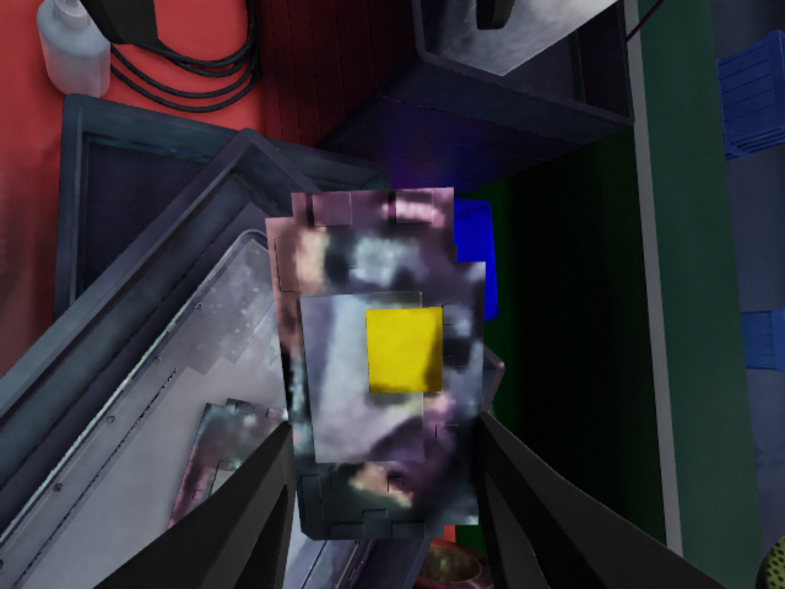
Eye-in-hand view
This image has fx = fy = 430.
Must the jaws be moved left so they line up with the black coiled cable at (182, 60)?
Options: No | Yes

Yes

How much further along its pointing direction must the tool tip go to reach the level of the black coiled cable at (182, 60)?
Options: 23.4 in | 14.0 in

14.0 in

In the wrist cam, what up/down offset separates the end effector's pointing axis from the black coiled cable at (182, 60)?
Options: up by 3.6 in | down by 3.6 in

up by 3.6 in

